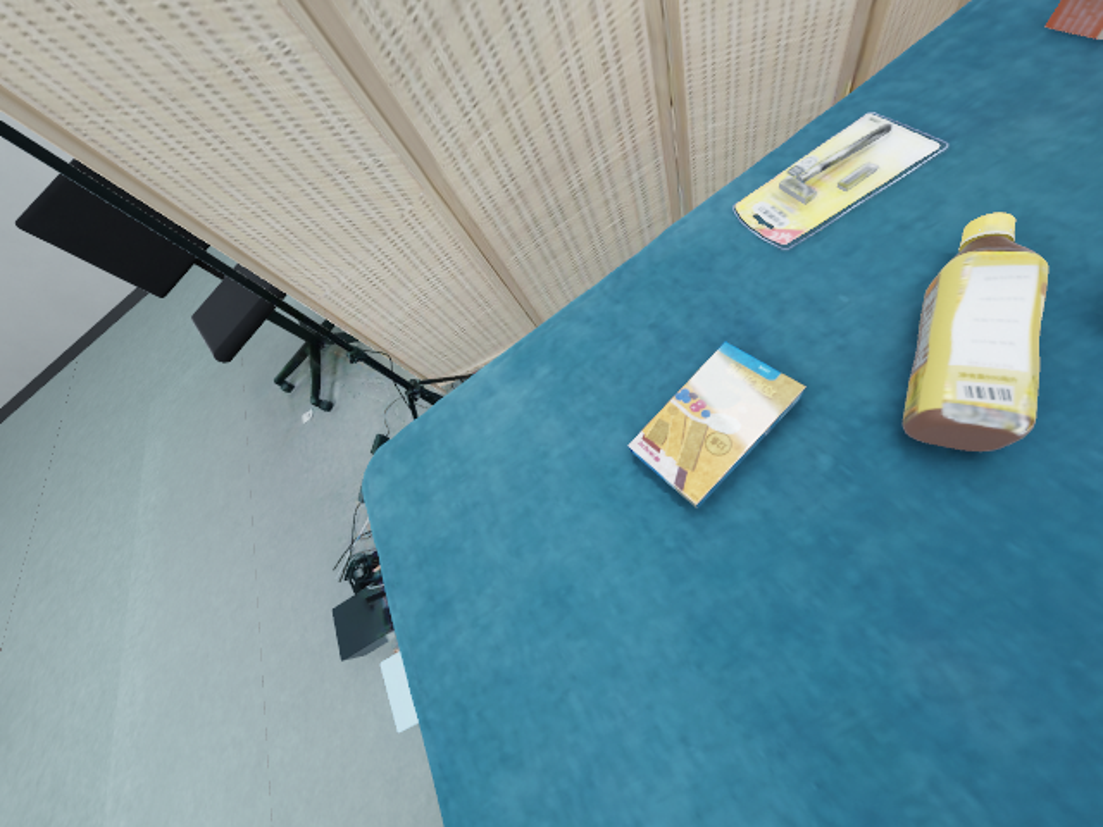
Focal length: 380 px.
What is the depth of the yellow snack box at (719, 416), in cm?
37.5
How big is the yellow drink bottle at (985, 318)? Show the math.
Physical span: about 18.4 cm
Edge pixels: (964, 449), (999, 236)
Span in pixels = sqrt((999 - 964)^2 + (449 - 236)^2) = 216 px
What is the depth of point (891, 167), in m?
0.423
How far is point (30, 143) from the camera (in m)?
0.464
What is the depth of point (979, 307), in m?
0.295
